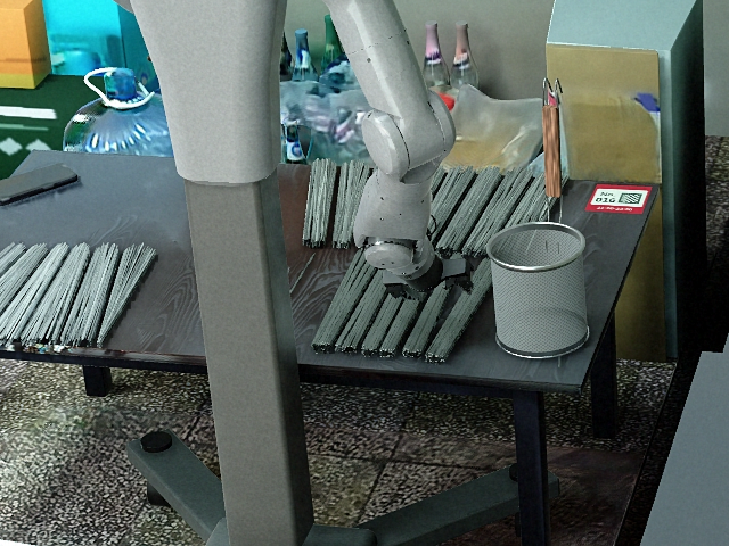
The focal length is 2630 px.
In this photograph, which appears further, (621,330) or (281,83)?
(281,83)

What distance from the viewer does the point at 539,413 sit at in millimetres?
4180

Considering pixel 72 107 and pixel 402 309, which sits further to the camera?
pixel 72 107

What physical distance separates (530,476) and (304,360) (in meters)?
0.409

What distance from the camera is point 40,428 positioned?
504.2cm

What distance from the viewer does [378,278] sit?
4.404 meters

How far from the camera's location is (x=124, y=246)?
181.59 inches

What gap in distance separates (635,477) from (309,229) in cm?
75.0

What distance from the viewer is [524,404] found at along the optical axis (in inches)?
164.41

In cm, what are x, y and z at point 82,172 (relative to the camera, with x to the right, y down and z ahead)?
(-52.3, -18.7, 488.8)

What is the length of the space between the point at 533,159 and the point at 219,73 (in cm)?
182.6

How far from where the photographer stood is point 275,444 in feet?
13.501

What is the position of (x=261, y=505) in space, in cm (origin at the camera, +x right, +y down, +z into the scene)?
(-16.4, 37.0, 418.1)

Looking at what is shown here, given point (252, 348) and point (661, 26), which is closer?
point (252, 348)

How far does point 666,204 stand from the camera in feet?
16.175

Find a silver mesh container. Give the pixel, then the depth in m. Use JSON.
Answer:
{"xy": [549, 249], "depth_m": 4.227}

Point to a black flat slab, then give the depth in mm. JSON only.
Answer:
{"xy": [10, 188], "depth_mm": 4825}

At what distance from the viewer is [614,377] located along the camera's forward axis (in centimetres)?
480.5

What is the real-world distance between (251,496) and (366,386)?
0.852 feet
